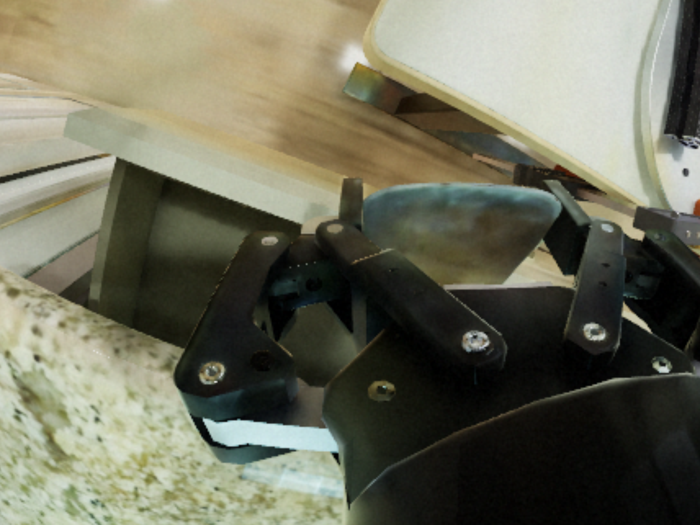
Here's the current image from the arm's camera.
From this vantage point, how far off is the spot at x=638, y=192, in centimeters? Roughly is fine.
20 cm.
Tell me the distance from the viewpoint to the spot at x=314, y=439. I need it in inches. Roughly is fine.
3 in.
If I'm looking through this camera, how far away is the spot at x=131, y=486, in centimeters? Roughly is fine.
20 cm.
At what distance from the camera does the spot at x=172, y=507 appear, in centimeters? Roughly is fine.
20 cm.
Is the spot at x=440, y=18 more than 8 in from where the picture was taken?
No.
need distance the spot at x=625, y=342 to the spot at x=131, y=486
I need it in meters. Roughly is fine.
0.24 m.
